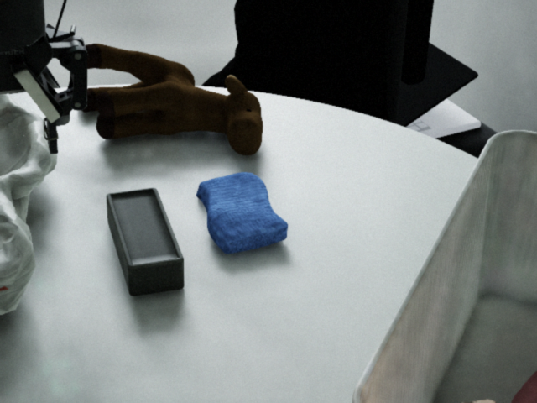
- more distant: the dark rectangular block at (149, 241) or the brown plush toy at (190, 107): the brown plush toy
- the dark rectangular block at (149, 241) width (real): 5.7 cm
